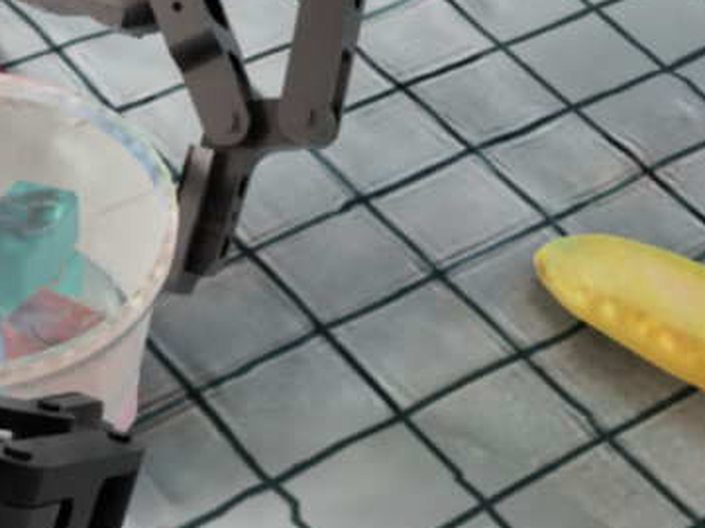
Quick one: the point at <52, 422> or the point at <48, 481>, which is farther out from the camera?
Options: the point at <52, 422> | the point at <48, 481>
the point at <52, 422>
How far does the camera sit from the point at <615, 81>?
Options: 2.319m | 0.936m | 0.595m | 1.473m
0.595m
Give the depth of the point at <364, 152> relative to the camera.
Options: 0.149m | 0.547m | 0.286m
0.547m
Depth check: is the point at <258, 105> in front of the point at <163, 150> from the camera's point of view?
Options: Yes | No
Yes
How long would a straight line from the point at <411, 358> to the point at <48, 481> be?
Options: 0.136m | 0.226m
0.226m
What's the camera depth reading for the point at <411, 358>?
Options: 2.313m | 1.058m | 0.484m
0.484m
